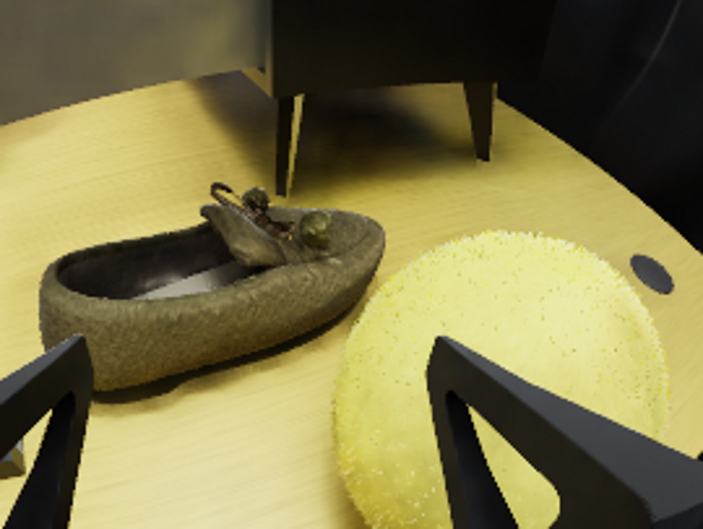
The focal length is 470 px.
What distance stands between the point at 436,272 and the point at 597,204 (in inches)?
17.26

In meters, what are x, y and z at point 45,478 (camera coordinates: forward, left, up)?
(0.080, 0.066, -0.048)

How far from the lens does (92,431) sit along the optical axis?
23.6cm

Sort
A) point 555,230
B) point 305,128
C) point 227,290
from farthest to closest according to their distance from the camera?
point 305,128, point 555,230, point 227,290

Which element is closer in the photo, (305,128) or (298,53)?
(298,53)

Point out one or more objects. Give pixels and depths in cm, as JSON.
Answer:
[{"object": "brown fuzzy shoe", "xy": [259, 300], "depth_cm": 25.8}]

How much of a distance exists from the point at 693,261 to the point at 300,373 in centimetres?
50.2

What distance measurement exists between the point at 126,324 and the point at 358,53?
27.3 centimetres

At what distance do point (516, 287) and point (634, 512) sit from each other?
0.123 meters

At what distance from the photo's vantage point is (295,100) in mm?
394

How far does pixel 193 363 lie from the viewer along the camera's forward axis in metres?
0.252

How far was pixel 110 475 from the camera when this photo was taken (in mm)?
218

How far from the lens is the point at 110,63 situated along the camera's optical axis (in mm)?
280

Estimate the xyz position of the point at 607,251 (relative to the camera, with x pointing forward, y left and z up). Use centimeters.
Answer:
(45.8, -27.7, 1.7)

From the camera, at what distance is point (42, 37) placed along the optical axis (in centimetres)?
23.9

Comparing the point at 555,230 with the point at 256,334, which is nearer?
the point at 256,334

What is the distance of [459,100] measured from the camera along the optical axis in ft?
2.334

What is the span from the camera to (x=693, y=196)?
548 mm
